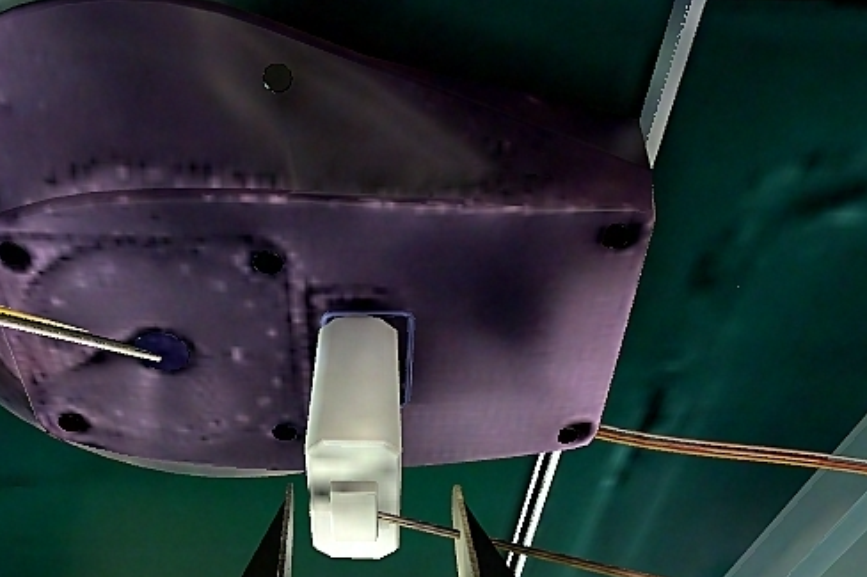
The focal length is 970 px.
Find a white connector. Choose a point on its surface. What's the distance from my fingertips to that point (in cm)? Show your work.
Where the fingertips would meet: at (372, 495), depth: about 14.9 cm
White connector: at (345, 499), depth: about 14.3 cm
Ahead = object depth - fingertip depth = 14.3 - 14.9 = -0.6 cm
Right of the fingertips: about -0.4 cm
Down from the fingertips: about 0.0 cm
Distance = sqrt(ahead^2 + right^2 + down^2) = sqrt((-0.6)^2 + (-0.4)^2 + 0.0^2) = 0.7 cm
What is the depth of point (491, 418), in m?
0.182
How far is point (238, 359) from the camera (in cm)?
17.1
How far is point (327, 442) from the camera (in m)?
0.138
